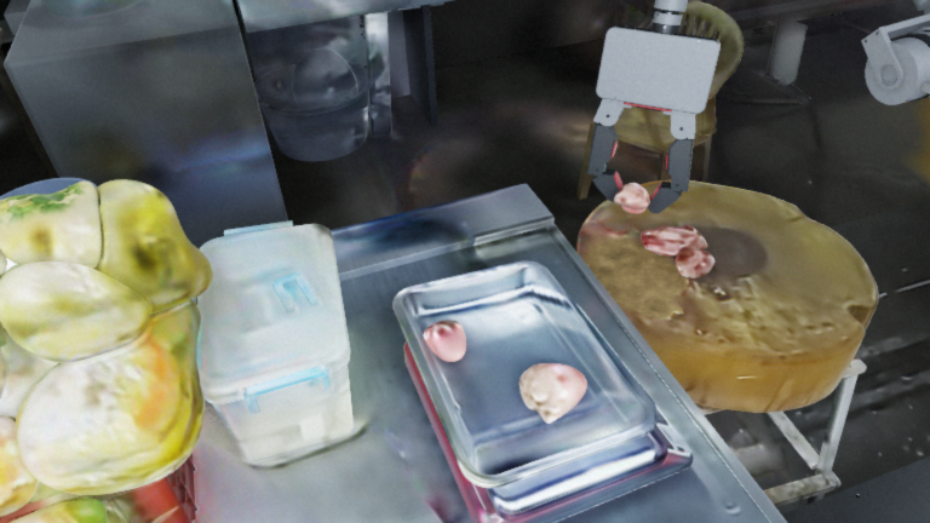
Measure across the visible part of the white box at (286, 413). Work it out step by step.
Physical size: about 17.2 cm
Edge pixels: (227, 430), (350, 395)
Size in the image = sqrt((350 - 227)^2 + (430 - 395)^2) = 128 px
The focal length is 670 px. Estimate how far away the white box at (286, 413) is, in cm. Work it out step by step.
Depth = focal length * physical size / size in the image = 670 * 17.2 / 128 = 90.0 cm
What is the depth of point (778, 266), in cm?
137.5
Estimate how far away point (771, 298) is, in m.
1.305
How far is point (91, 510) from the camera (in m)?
0.747
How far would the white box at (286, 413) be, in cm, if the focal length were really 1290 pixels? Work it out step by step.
Depth = focal length * physical size / size in the image = 1290 * 17.2 / 128 = 173.3 cm
